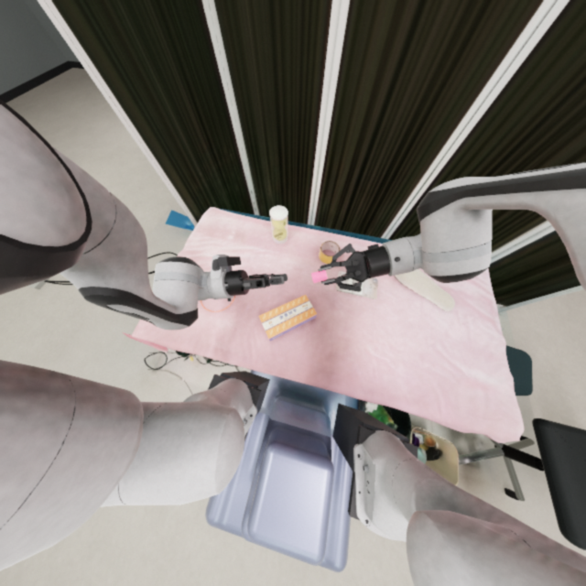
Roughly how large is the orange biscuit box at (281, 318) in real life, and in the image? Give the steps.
Actual span ≈ 19.7 cm
Edge pixels: (264, 328), (311, 304)
Span in the image = √((311 - 264)² + (328 - 304)²) = 53 px
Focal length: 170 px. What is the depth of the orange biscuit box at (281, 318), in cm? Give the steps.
Distance = focal length × actual span / span in the image = 170 × 19.7 / 53 = 63.2 cm
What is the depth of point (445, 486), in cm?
31.4
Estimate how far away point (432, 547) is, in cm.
20.4
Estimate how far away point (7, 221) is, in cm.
7.1
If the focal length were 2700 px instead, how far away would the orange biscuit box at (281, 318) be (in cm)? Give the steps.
Distance = focal length × actual span / span in the image = 2700 × 19.7 / 53 = 1003.6 cm
